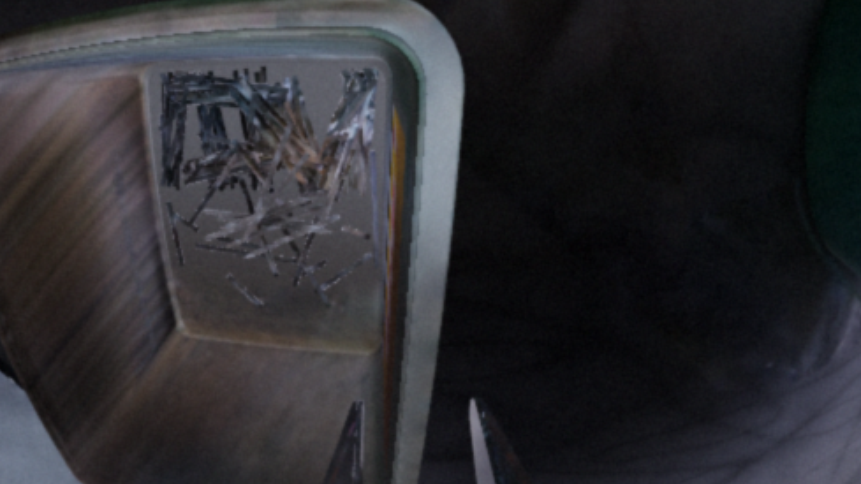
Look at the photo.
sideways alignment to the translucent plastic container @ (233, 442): left: 8.0 cm
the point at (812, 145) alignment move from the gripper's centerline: right: 26.8 cm; up: 3.5 cm
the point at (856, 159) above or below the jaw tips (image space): above
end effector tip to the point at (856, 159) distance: 27.9 cm
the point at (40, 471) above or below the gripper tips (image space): below
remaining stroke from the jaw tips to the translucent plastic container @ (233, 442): 4.4 cm
